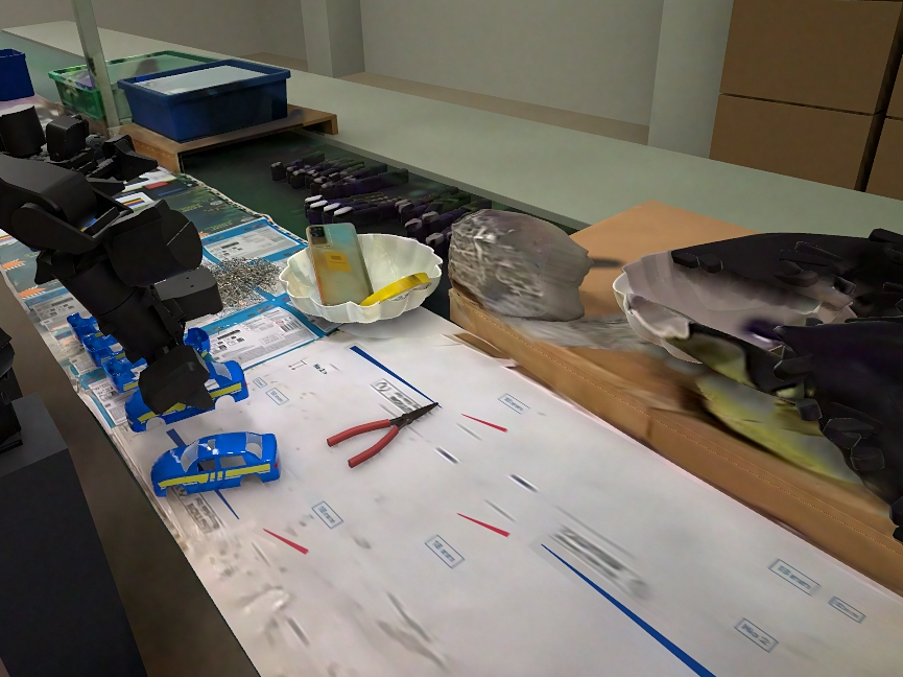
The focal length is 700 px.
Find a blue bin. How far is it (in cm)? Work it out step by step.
Pixel: (230, 107)
Endpoints: (131, 115), (286, 85)
Size in pixels = √((286 - 131)² + (115 - 85)²) = 158 px
Physical size ≈ 41.7 cm
Distance from the camera = focal length · physical size / size in pixels = 700 · 41.7 / 158 = 184.7 cm
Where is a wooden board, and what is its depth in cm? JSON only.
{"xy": [160, 152], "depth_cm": 164.0}
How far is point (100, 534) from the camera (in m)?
1.631
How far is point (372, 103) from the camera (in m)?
2.092
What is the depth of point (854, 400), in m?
0.552
